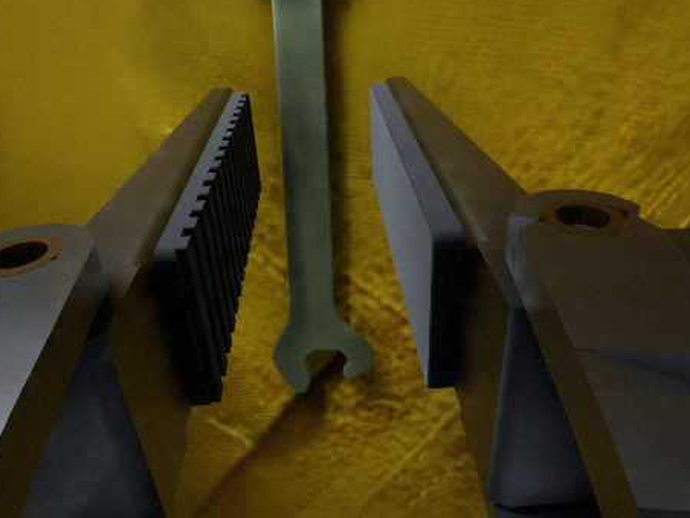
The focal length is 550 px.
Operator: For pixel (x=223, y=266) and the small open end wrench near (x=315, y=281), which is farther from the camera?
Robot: the small open end wrench near (x=315, y=281)
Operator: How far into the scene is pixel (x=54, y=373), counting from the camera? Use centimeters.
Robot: 3.2 cm
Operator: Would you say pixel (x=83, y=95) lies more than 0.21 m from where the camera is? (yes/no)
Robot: no
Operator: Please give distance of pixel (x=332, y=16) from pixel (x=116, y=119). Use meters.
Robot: 0.057 m
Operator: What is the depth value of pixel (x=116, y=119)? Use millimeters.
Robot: 132 mm
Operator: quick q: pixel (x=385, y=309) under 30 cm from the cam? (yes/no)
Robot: yes
